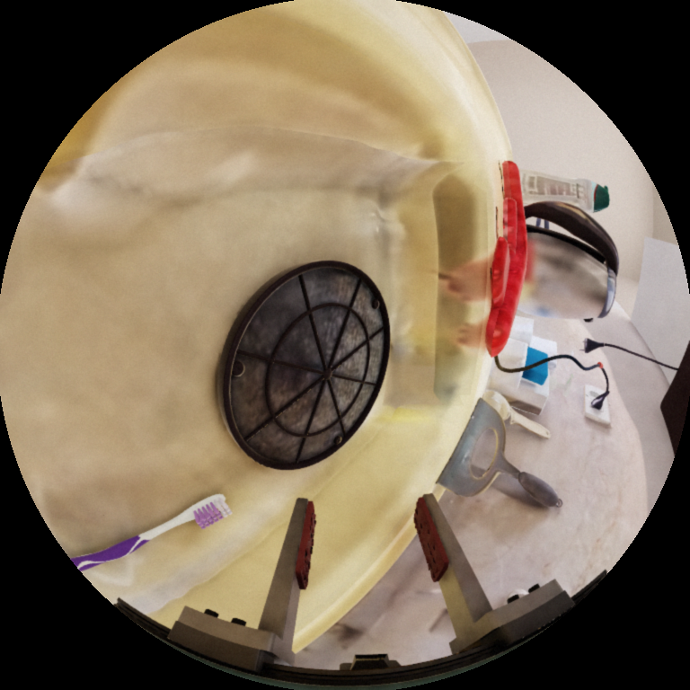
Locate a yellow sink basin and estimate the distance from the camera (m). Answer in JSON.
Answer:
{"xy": [377, 105], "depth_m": 0.073}

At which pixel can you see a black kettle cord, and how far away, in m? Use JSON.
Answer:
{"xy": [600, 399], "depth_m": 0.300}

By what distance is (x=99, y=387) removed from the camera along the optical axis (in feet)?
0.202

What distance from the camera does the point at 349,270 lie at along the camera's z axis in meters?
0.174

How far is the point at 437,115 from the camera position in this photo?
88mm

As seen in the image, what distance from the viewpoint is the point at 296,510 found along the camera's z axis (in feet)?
0.275

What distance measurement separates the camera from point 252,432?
0.144 m

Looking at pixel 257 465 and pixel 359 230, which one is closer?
pixel 257 465

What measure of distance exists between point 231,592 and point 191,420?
0.585ft

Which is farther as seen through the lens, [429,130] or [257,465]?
[257,465]

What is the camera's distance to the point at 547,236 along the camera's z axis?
0.829 feet

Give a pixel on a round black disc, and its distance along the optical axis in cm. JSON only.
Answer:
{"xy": [334, 334], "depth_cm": 18.4}

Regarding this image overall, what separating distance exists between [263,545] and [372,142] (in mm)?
330

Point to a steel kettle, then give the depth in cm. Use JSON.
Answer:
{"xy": [559, 260], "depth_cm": 23.8}

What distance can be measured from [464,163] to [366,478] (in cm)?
31.8

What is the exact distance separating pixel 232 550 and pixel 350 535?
115 mm

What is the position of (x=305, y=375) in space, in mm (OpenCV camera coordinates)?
(-28, 22, 171)

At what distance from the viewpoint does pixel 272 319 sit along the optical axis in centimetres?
13.9

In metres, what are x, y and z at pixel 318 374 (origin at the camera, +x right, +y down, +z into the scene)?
(-0.020, 0.022, 0.180)

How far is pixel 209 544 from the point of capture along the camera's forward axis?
133mm

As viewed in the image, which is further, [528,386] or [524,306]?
[528,386]

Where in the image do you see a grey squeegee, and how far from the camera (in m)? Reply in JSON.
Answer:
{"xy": [456, 469], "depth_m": 0.253}

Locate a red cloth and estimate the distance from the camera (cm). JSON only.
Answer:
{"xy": [499, 320], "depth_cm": 21.0}
